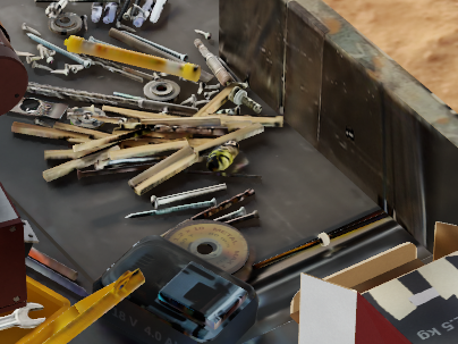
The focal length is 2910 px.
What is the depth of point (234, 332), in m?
2.31
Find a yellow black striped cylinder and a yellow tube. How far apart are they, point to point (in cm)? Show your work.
Yellow black striped cylinder: at (231, 150), depth: about 249.3 cm
Yellow tube: at (86, 49), depth: about 261.4 cm
Offset in the image plane: about 15.0 cm
Depth offset = 261.4 - 249.3 = 12.1 cm
Distance = sqrt(offset in the image plane^2 + depth offset^2) = sqrt(15.0^2 + 12.1^2) = 19.3 cm
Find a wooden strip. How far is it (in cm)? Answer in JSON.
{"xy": [147, 172], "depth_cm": 247.9}
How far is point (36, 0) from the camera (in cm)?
269.3
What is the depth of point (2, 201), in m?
2.16
